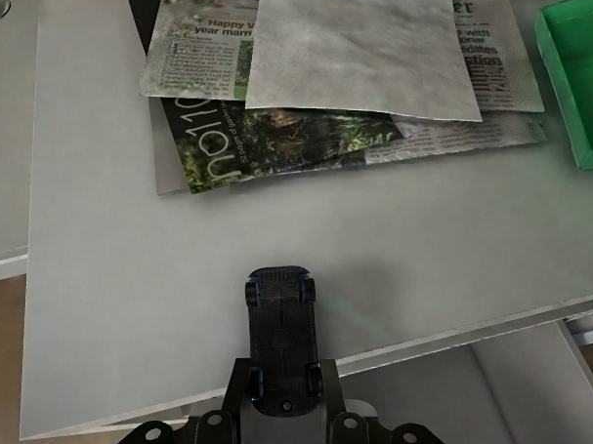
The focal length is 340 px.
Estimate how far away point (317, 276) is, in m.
0.202
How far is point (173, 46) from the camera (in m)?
0.240
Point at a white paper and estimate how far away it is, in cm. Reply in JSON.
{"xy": [327, 37], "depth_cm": 23.1}
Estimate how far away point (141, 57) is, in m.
0.271
